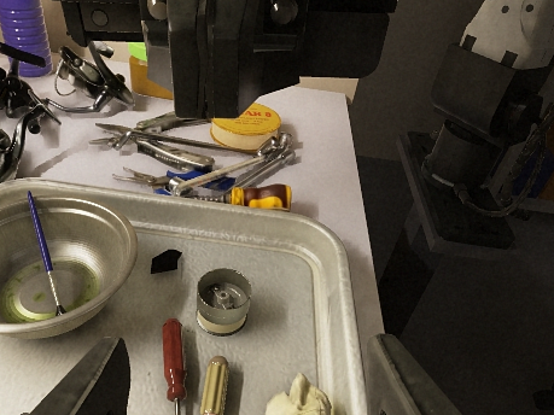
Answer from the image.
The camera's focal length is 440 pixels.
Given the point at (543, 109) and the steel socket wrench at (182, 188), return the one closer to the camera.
The steel socket wrench at (182, 188), by the look of it.
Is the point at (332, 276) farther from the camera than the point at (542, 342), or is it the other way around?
The point at (542, 342).
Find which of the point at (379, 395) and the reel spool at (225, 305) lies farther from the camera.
It's the reel spool at (225, 305).
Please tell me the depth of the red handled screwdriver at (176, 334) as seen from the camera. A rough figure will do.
It's 30 cm away.
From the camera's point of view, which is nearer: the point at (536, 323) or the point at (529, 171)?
That would be the point at (536, 323).
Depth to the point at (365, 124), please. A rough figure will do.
It's 196 cm away.
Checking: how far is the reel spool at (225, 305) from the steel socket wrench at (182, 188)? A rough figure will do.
Close to 14 cm.
